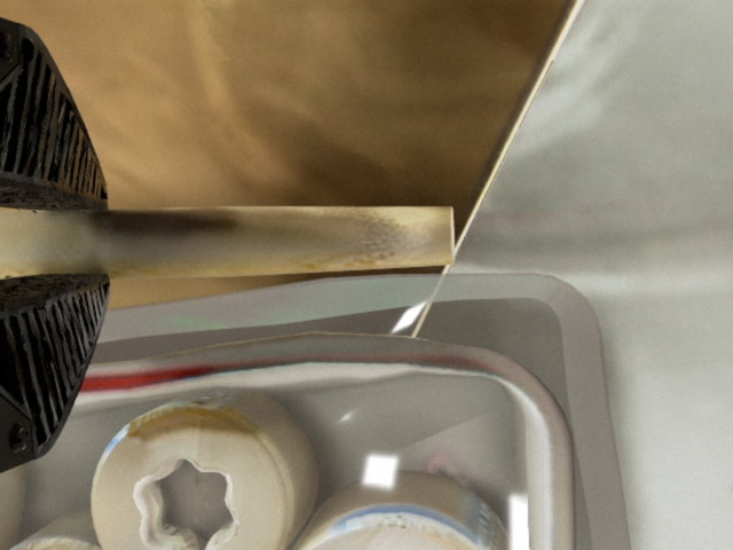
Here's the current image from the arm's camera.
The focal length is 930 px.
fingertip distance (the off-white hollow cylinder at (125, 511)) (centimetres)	8.7
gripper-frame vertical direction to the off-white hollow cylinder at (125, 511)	down
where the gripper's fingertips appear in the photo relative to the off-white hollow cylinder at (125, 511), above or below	above
